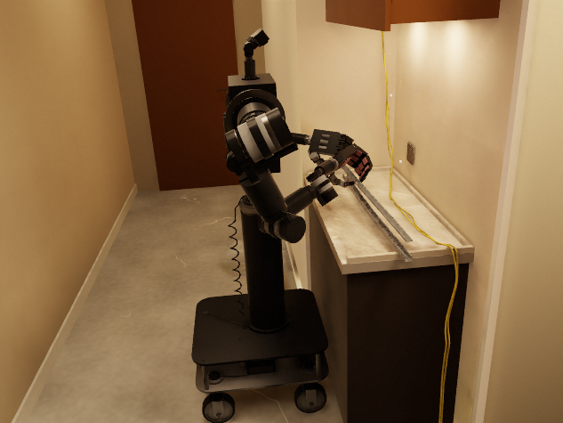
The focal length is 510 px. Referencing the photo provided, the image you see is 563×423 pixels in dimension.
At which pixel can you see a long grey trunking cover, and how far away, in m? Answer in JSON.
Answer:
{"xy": [381, 207], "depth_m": 2.018}

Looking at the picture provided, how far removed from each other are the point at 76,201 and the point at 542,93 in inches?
114.58

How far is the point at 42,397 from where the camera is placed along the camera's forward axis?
2568 mm

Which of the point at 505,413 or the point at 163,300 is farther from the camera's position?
the point at 163,300

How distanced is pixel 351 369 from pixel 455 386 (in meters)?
0.456

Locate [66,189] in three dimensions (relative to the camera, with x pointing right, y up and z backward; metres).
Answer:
(-1.374, 0.142, -3.266)

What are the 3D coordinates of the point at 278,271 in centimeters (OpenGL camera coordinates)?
(-1.2, -26.1, -223.9)

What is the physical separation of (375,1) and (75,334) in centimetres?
253.1

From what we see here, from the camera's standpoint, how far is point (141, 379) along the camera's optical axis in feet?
8.711

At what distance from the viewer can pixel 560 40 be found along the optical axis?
4.657 ft

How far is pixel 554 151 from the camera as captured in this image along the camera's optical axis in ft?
5.063

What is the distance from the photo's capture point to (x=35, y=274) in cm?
268.4

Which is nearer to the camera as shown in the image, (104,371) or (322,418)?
(322,418)

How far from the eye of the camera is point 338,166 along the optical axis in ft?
7.141

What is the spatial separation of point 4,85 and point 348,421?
2.239 metres

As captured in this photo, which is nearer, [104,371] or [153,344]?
[104,371]

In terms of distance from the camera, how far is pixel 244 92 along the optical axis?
5.945 feet

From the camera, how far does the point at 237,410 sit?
2.424m
